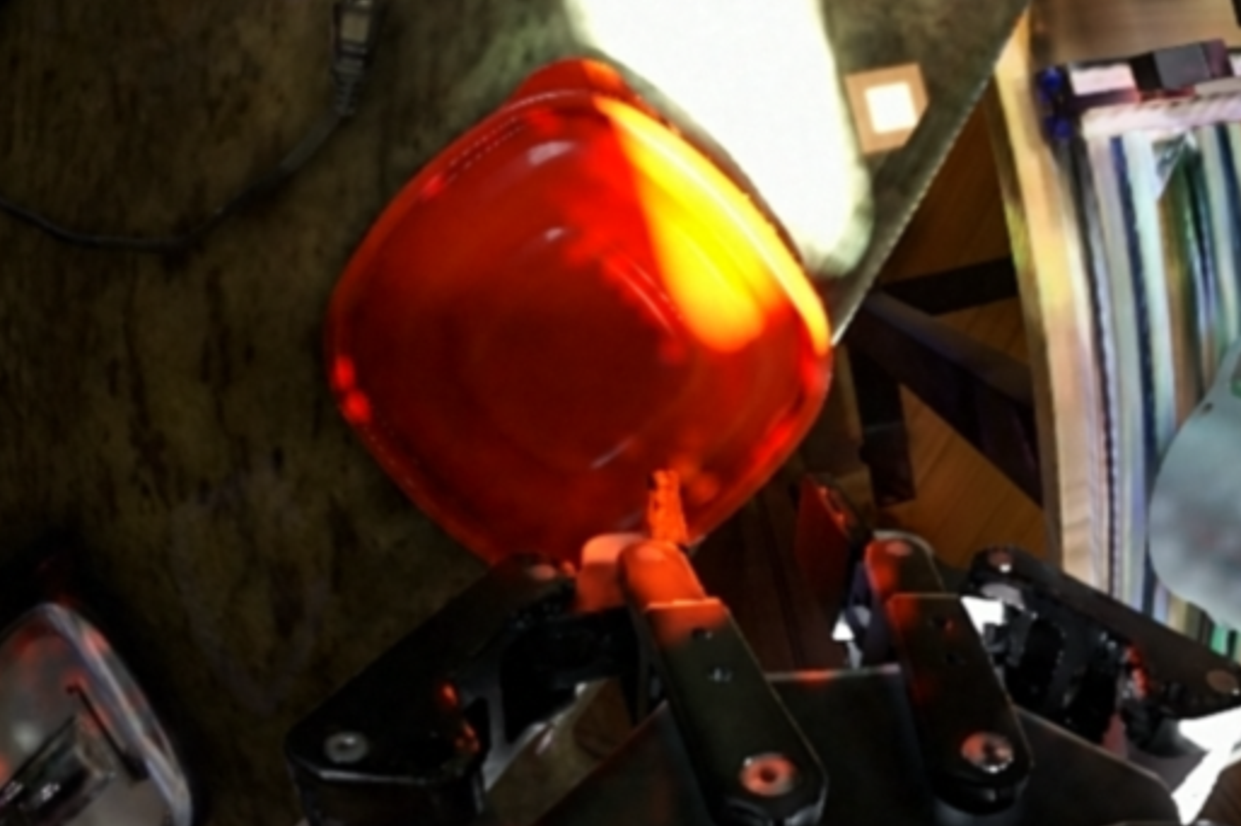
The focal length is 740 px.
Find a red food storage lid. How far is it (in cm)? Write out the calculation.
Pixel: (462, 307)
Edges: (412, 181), (738, 506)
Span in the image = √((738 - 412)² + (506 - 181)²) = 460 px
Actual span ≈ 15.7 cm
Depth = focal length · actual span / span in the image = 740 · 15.7 / 460 = 25.3 cm
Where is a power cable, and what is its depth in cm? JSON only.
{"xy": [353, 30], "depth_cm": 21.0}
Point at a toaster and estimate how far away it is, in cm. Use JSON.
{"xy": [25, 807], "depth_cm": 17.9}
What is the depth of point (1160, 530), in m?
0.328
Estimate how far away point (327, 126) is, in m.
0.226
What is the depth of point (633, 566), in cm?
11.8
